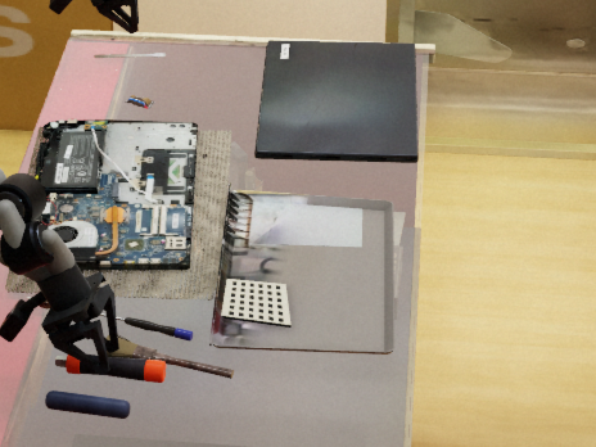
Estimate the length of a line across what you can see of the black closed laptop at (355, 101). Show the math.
Real size ≈ 24.7 cm
Endpoints: (260, 99), (417, 103)
Size in the image = √((417 − 260)² + (103 − 99)²) = 157 px
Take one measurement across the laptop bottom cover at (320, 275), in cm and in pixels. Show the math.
Real size ≈ 24.5 cm
Endpoints: (219, 264), (394, 284)
Size in the image = √((394 − 219)² + (284 − 264)²) = 176 px
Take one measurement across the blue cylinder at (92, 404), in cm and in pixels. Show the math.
Real size ≈ 11.0 cm
Endpoints: (45, 398), (129, 410)
Size in the image = √((129 − 45)² + (410 − 398)²) = 85 px
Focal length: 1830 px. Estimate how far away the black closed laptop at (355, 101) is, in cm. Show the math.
Distance = focal length × real size ÷ size in the image = 1830 × 24.7 ÷ 157 = 287.9 cm
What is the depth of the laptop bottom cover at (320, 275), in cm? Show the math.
Distance = focal length × real size ÷ size in the image = 1830 × 24.5 ÷ 176 = 254.7 cm
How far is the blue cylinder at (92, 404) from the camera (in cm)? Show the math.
Distance = focal length × real size ÷ size in the image = 1830 × 11.0 ÷ 85 = 236.8 cm
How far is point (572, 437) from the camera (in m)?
3.541
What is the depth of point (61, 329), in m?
2.325
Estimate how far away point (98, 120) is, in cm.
290.9
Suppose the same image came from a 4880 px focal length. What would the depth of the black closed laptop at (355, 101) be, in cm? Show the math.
Distance = focal length × real size ÷ size in the image = 4880 × 24.7 ÷ 157 = 767.7 cm
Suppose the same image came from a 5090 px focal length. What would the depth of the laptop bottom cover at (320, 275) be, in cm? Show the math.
Distance = focal length × real size ÷ size in the image = 5090 × 24.5 ÷ 176 = 708.6 cm
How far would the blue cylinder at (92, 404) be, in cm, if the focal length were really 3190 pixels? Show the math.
Distance = focal length × real size ÷ size in the image = 3190 × 11.0 ÷ 85 = 412.8 cm
